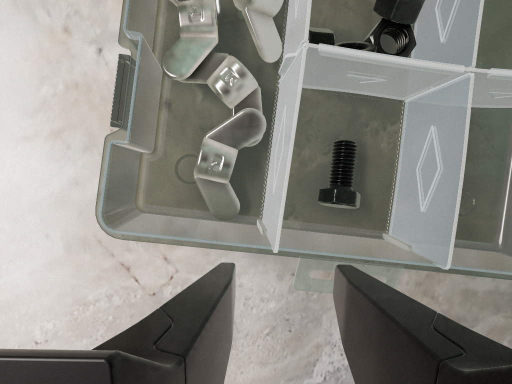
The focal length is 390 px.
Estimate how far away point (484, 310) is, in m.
0.21
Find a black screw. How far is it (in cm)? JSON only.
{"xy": [345, 149], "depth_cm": 18.1}
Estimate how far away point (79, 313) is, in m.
0.19
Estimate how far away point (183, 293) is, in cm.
8.1
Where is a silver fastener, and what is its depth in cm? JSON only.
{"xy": [220, 204], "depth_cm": 18.3}
